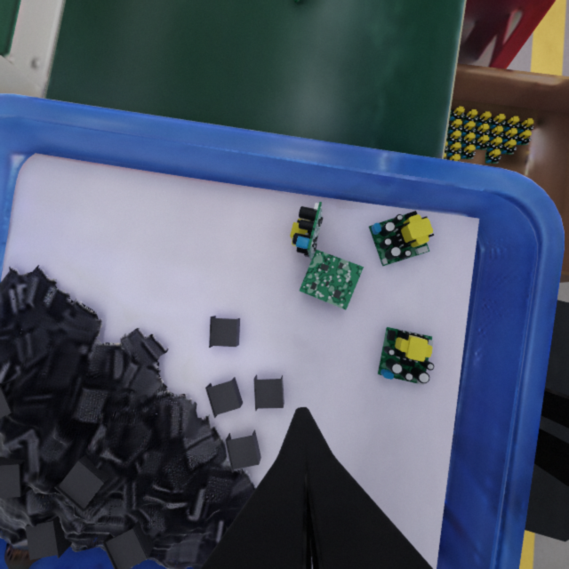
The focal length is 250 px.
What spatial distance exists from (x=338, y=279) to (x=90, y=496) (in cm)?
20.4

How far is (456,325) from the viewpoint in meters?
0.178

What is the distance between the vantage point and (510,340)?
0.162 metres

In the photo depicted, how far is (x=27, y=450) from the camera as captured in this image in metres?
0.155

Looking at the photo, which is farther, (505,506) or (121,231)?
(121,231)

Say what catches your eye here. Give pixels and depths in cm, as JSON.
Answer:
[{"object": "green circuit board", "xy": [332, 289], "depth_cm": 17.0}]

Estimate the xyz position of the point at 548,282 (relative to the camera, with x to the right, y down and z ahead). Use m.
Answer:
(0.167, -0.001, 0.156)

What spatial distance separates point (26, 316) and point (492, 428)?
0.347 m

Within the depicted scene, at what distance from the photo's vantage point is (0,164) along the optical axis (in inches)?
7.69

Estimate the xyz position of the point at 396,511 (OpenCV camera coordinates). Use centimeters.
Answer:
(8.0, 16.2, 17.5)

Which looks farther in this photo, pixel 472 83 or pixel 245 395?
pixel 472 83

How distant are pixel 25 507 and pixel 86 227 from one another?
195 millimetres

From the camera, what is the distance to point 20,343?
18.1 centimetres

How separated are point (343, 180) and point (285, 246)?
63 millimetres

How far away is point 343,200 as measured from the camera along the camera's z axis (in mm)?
191

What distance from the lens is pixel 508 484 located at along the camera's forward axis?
15.2 centimetres

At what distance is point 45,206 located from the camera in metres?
0.204

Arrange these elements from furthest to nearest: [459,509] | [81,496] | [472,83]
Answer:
[472,83]
[459,509]
[81,496]
